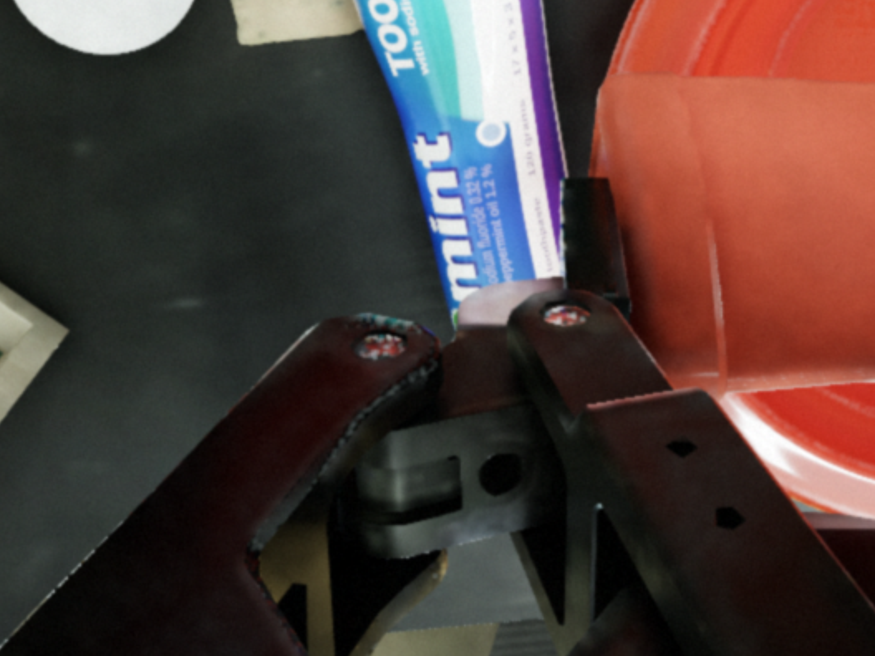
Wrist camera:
Is the separation between the toothpaste tube near (x=461, y=53) and the tool tip below 20 centimeters? Reply YES or NO.
YES
